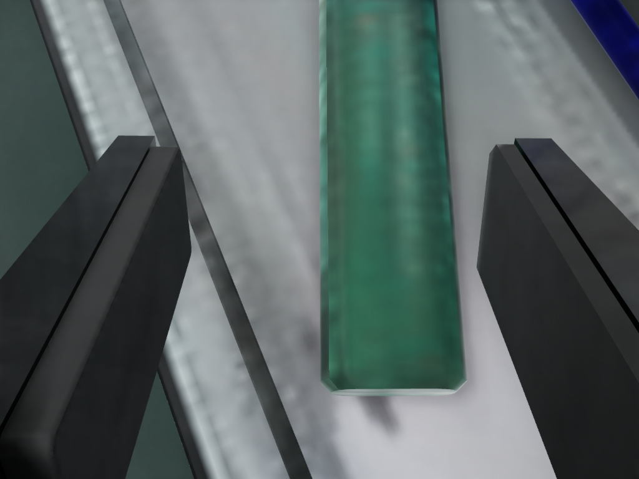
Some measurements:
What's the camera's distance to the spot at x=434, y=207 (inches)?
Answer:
3.9 inches or so.
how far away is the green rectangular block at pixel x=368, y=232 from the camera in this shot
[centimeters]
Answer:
Estimated at 9.6 centimeters.
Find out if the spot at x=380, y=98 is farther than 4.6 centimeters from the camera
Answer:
Yes.
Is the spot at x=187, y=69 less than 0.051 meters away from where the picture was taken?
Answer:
No.
